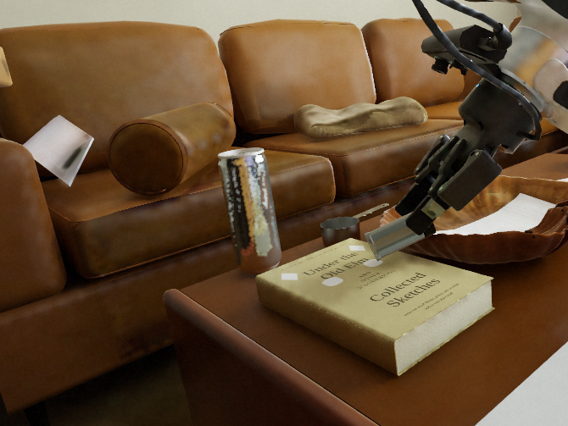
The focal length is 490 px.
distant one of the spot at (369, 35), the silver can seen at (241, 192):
the spot at (369, 35)
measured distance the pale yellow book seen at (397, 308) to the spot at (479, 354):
0.077 m
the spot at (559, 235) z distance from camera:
0.476 m
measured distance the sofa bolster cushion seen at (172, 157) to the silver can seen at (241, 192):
0.484 m
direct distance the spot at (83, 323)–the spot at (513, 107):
0.919 m
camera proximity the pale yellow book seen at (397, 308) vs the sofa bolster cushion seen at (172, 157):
the pale yellow book
